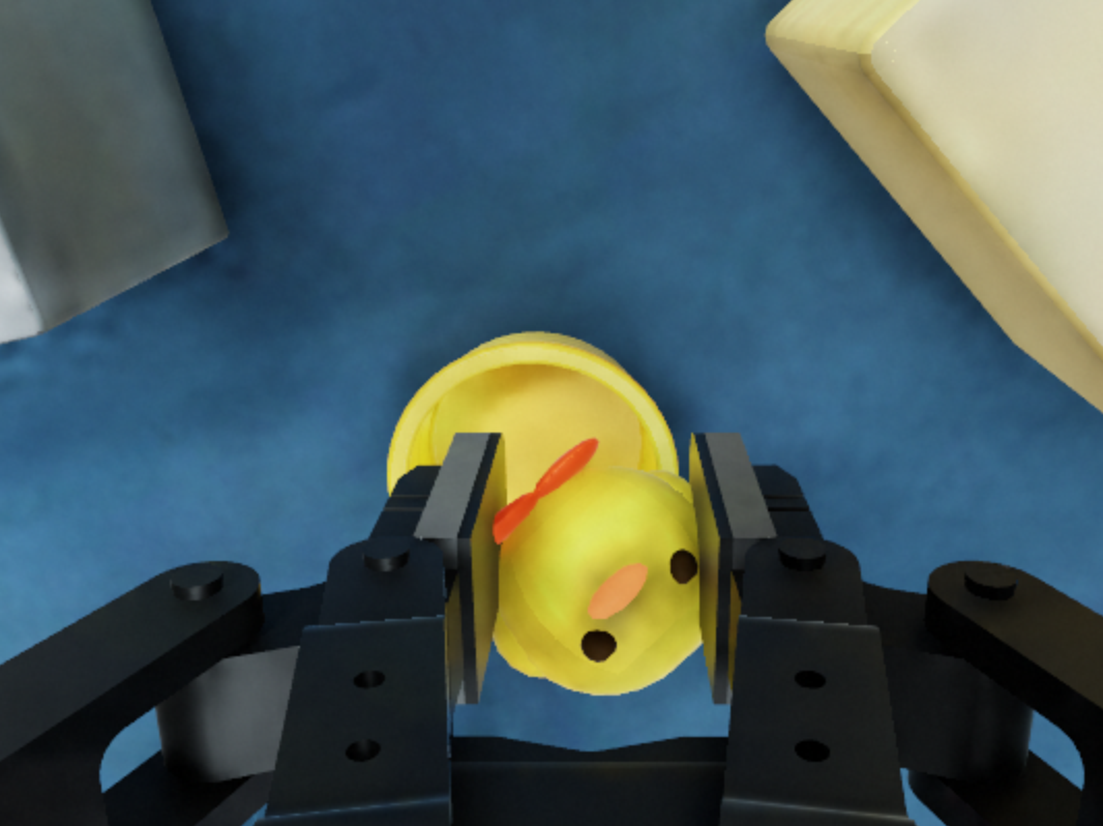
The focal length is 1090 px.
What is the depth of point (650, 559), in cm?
14.3
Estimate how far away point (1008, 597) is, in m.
0.11
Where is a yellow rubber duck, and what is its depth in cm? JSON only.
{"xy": [594, 630], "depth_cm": 14.1}
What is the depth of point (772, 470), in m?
0.15
